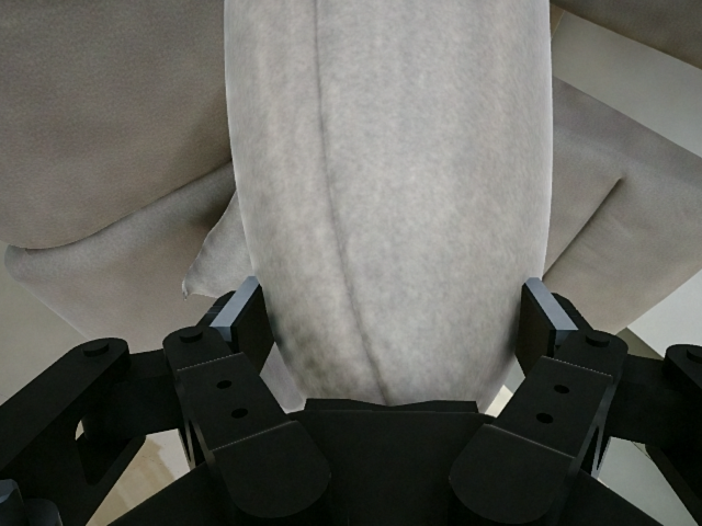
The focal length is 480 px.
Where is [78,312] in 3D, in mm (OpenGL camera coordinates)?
(-386, -71, -703)

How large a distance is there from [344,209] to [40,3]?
43.2cm

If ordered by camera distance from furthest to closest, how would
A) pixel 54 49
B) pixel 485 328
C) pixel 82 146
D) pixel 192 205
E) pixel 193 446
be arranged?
pixel 192 205 → pixel 82 146 → pixel 54 49 → pixel 485 328 → pixel 193 446

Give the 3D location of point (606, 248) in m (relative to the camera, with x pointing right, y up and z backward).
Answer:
(0.471, 0.027, -0.864)

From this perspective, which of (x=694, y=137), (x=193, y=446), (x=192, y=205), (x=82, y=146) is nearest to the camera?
(x=193, y=446)

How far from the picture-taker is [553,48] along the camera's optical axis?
1266mm

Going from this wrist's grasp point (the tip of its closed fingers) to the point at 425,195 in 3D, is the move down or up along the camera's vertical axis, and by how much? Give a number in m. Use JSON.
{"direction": "up", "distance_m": 0.028}

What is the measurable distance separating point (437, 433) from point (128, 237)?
64.0 cm

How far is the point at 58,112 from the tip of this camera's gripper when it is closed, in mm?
466

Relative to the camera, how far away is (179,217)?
665 mm

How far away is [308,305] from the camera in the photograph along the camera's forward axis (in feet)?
0.368

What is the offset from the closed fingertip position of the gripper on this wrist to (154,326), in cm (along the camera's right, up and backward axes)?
(-33.8, -9.2, -66.1)

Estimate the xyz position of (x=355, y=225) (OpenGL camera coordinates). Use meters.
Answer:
(0.001, 0.009, -0.110)

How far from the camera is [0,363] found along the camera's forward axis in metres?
1.242

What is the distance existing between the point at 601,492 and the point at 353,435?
1.44 inches

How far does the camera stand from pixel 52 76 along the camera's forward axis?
44.9 centimetres

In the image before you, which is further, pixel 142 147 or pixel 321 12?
pixel 142 147

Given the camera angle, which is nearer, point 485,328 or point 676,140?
point 485,328

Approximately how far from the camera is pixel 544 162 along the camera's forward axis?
153 millimetres

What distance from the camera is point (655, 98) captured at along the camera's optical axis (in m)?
1.132

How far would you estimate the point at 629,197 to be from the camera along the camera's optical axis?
29.83 inches

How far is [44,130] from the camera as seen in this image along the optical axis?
483mm

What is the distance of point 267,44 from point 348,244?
0.068m

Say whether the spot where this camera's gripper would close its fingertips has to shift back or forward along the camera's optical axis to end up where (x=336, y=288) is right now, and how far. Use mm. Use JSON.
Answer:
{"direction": "back", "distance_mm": 44}

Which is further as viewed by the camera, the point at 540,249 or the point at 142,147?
the point at 142,147

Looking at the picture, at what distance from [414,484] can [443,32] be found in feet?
0.365
